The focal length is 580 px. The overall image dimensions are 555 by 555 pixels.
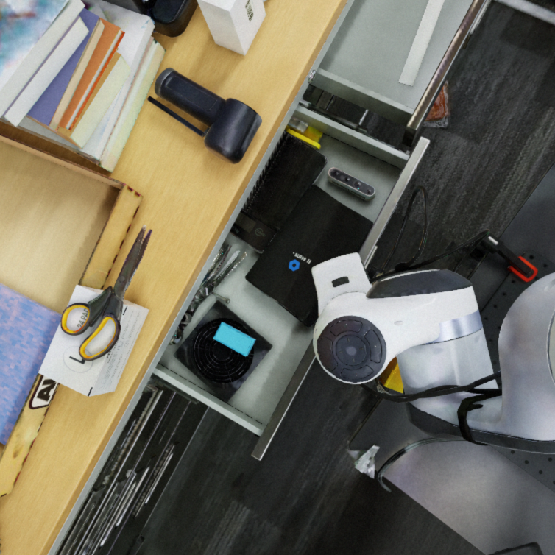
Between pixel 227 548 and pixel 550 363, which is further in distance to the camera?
pixel 227 548

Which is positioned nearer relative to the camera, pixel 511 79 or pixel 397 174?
pixel 397 174

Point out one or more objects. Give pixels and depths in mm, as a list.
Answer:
- ruler strip [433, 15]: 1026 mm

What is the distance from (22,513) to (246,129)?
26.20 inches

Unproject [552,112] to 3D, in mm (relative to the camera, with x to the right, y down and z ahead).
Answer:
(829, -500, 1786)

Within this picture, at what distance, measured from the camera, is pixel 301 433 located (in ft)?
5.781

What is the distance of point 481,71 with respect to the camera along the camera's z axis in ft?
5.985

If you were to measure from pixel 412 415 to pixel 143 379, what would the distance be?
444 millimetres

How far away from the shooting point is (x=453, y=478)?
3.179 feet

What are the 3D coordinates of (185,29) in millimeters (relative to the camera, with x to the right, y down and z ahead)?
(-146, -395, 908)

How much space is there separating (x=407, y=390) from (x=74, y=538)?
675 mm

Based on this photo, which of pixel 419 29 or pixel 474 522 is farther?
pixel 419 29

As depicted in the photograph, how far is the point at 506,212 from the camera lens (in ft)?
5.802

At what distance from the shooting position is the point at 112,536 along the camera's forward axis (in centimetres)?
124.6

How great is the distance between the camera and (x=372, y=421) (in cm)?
99.3

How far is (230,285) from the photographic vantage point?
3.321 feet

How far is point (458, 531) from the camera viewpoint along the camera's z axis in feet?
3.147

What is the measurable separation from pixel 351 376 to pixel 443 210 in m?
1.315
